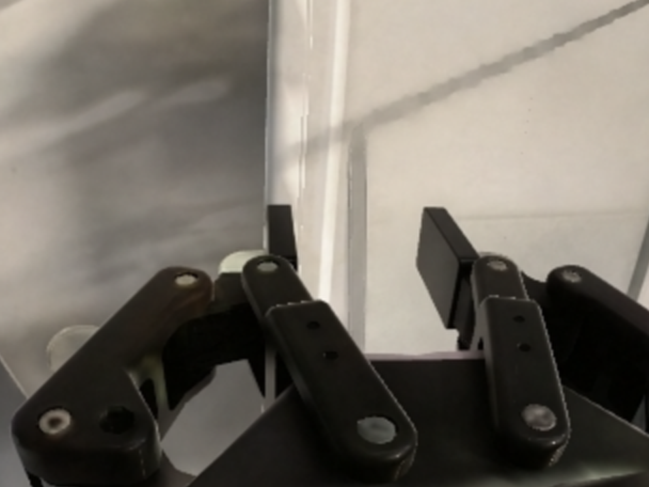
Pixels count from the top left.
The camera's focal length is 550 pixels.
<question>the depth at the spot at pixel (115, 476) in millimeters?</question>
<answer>approx. 73 millimeters</answer>
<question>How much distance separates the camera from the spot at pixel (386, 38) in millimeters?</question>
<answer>approx. 185 millimeters</answer>
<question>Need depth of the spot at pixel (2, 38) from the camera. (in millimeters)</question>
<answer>approx. 271 millimeters</answer>
